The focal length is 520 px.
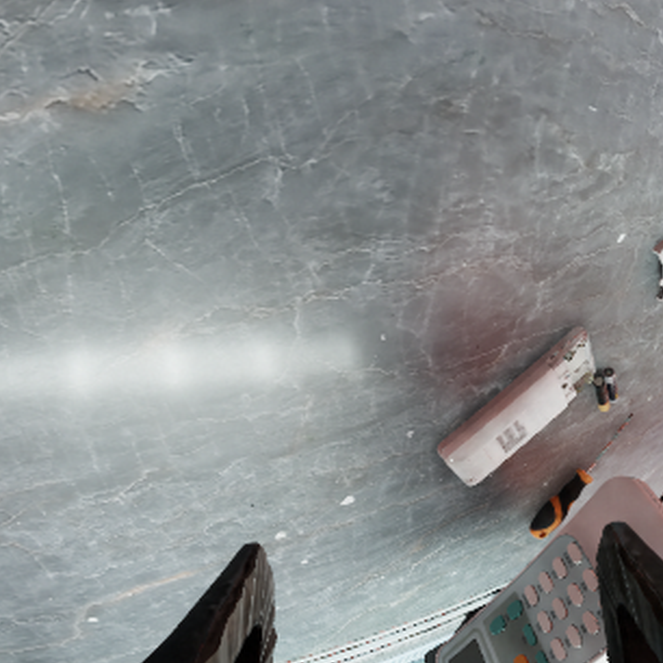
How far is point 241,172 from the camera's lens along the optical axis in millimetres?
183

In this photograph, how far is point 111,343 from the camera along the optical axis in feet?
0.649

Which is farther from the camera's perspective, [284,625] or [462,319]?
[284,625]

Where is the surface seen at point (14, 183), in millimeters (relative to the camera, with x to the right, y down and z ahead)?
(-110, -50, 151)

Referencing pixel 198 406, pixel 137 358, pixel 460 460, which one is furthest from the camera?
pixel 460 460

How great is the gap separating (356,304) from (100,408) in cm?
12.4

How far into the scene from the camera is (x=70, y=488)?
22.5 cm

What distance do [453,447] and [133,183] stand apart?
0.239 m

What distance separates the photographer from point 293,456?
274mm

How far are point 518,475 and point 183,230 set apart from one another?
0.334 meters

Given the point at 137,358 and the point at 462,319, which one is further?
the point at 462,319

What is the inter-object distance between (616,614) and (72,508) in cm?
24.3

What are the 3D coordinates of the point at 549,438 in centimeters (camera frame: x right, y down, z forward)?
(17.3, 8.7, 38.4)

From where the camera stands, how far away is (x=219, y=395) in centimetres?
23.3

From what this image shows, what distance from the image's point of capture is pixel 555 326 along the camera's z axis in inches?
12.06

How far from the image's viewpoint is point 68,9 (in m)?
0.129

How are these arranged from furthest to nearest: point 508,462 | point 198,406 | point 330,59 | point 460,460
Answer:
point 508,462
point 460,460
point 198,406
point 330,59

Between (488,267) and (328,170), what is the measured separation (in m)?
0.106

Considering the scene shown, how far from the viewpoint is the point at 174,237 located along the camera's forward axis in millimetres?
186

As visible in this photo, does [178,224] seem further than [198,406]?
No

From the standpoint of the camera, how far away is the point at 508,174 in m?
0.228

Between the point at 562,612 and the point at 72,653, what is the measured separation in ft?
1.083

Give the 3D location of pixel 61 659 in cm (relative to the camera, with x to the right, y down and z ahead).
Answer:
(-20.7, 23.0, 29.2)
